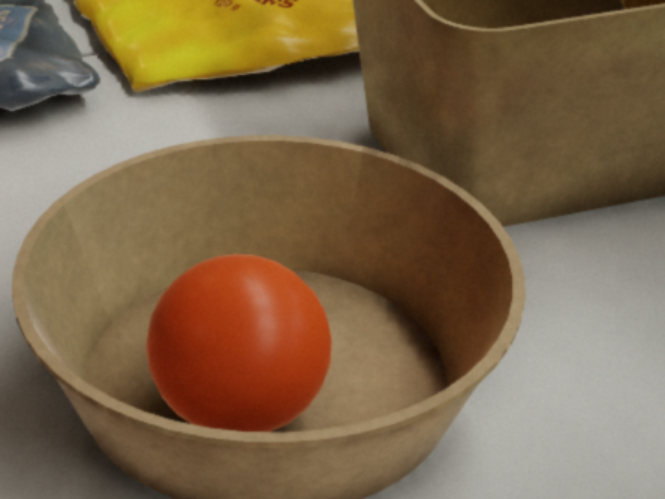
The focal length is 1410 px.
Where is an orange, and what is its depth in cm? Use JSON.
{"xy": [249, 375], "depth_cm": 38.5}
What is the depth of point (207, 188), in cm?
47.0
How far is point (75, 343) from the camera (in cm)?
43.5
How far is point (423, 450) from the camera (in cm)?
39.1
